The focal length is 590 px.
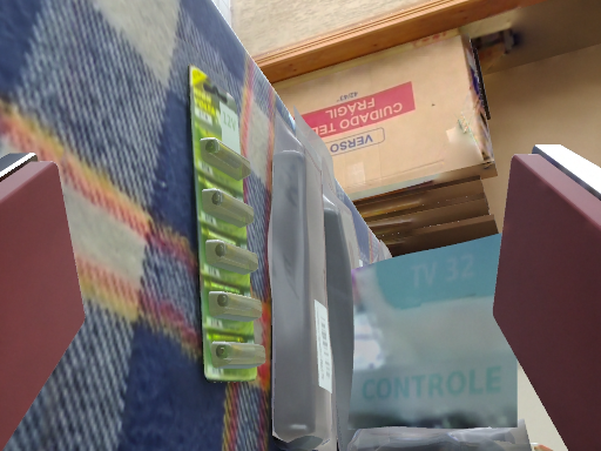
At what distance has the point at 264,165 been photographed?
1.174 feet

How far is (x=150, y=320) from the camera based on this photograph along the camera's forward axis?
0.737 ft

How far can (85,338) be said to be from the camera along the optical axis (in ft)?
0.63

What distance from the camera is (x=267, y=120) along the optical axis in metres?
0.38

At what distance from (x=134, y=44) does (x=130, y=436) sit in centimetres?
15.7

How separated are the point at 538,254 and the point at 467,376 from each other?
9.3 centimetres

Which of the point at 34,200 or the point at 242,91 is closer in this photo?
the point at 34,200

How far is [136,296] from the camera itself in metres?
0.22

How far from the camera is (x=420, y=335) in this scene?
162 millimetres

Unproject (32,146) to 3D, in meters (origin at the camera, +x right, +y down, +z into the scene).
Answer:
(-0.084, -0.025, 0.186)

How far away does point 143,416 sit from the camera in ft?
0.69

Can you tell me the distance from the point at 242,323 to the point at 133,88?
119 mm

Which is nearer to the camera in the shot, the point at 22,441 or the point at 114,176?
the point at 22,441

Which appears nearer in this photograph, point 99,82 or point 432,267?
point 432,267

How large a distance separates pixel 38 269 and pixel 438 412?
116 mm

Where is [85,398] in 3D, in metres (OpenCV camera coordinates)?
(-0.068, 0.054, 0.186)

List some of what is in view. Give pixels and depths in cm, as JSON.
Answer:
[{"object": "green battery card", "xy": [234, 310], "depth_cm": 26.5}, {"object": "bagged remote", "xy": [311, 401], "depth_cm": 29.7}]

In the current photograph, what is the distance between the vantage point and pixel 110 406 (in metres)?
0.20
